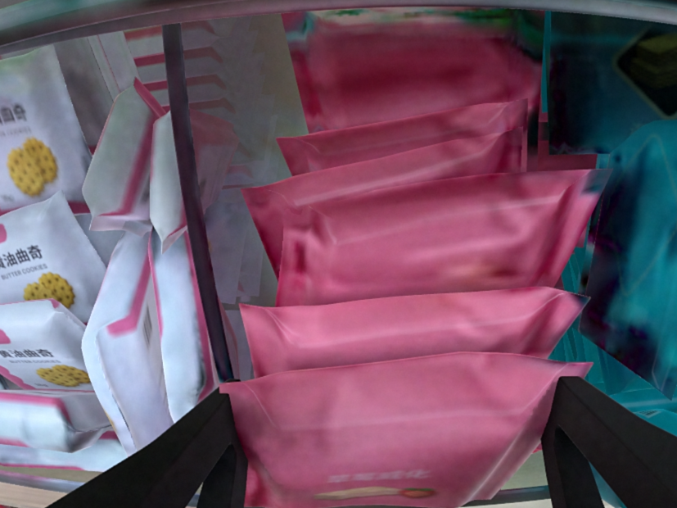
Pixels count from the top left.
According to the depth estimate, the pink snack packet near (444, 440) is 4 in from the camera.
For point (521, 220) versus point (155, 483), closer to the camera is point (155, 483).
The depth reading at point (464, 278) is 5 in.
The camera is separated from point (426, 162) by 5 in.
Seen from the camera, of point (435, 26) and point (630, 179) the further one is point (630, 179).
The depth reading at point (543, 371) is 4 in.
